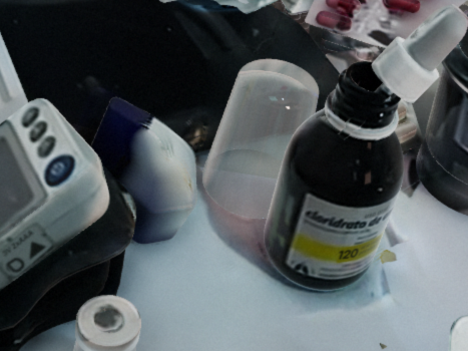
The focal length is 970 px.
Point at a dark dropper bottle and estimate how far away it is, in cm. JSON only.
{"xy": [345, 229], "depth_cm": 39.8}
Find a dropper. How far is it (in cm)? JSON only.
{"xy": [442, 33], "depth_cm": 35.0}
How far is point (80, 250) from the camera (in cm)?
37.0
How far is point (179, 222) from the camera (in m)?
0.42
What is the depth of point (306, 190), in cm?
39.3
